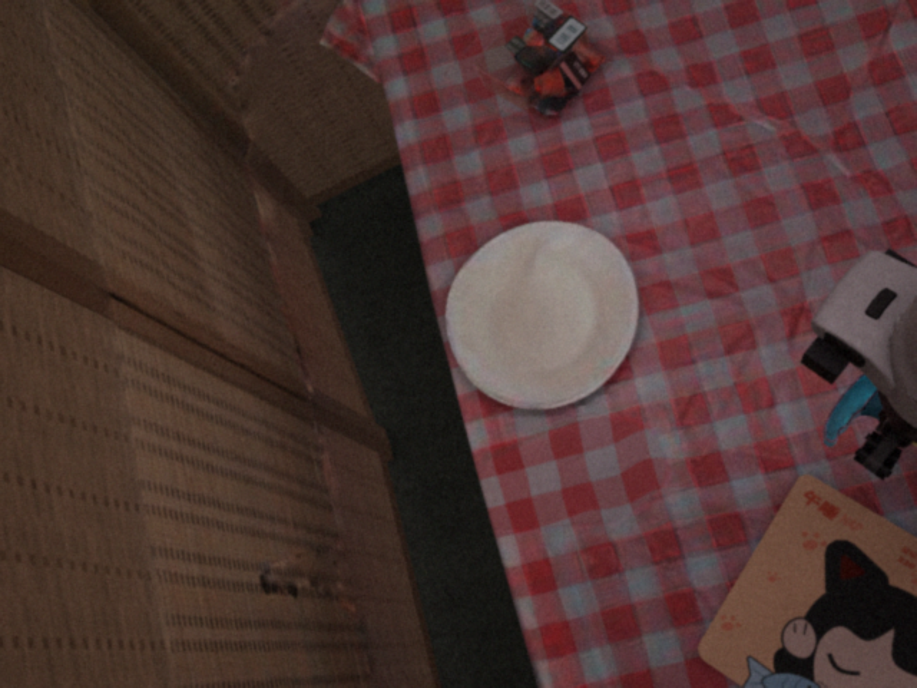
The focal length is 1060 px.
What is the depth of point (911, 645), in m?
0.946
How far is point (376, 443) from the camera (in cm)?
182.0
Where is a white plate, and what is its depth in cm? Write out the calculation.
Pixel: (525, 291)
Edge pixels: (455, 359), (631, 271)
Apparent size = √((631 - 455)² + (359 - 271)²) = 197 px
Physical size ≈ 20.5 cm
Depth = focal length × physical size / apparent size = 1060 × 20.5 / 197 = 110.3 cm
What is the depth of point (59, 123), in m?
1.113
